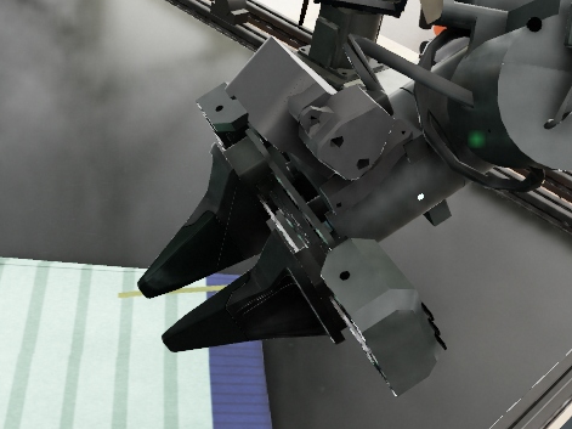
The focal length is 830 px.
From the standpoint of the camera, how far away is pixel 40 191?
1.969 ft

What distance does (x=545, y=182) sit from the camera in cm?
74.3

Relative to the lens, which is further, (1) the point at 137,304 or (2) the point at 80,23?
(2) the point at 80,23

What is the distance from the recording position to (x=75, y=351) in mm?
468

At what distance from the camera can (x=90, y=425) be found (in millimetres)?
428

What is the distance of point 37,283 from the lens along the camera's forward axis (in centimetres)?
50.8

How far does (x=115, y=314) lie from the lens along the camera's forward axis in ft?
1.63

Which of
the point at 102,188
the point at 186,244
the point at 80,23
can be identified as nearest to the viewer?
the point at 186,244

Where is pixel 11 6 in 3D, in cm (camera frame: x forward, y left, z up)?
(84.3, 27.4, 20.7)

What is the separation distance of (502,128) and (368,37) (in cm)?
51.0

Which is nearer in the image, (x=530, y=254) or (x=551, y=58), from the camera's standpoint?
(x=551, y=58)

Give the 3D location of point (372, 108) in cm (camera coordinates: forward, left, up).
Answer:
(31.8, -3.3, 4.0)

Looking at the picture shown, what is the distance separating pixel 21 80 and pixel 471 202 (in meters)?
0.40

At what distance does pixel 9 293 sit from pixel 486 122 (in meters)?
0.31

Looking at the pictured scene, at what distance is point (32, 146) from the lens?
64.5cm

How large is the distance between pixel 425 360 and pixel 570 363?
0.23 meters

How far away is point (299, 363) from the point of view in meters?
0.50

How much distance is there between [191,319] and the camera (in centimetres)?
37.0

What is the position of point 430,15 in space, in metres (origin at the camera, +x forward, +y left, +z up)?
(0.368, -0.064, 0.088)

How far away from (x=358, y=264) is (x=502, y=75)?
0.09 m

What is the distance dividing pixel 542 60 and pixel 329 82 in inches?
19.77

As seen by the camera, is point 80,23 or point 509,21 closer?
point 509,21

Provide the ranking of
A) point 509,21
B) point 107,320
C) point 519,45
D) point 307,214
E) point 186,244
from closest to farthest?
point 519,45 < point 509,21 < point 307,214 < point 186,244 < point 107,320
